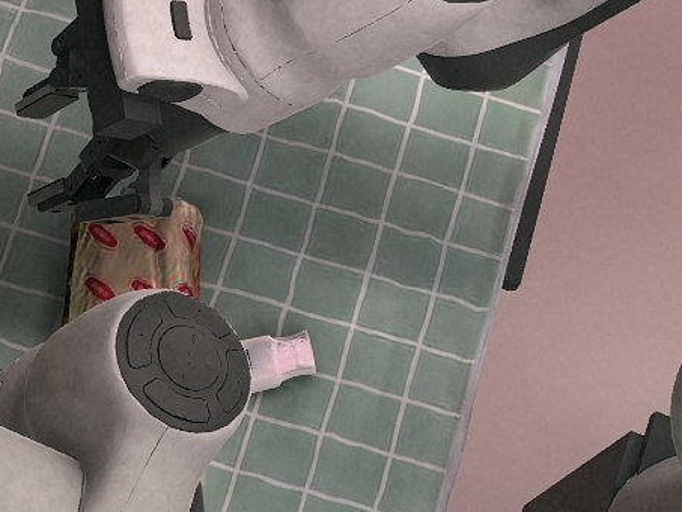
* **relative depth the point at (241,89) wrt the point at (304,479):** -9.0 inches
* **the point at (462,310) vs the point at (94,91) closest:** The point at (94,91)
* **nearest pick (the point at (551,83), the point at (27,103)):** The point at (27,103)
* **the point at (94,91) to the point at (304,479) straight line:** 13.5 inches
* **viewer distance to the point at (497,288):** 43.3 inches
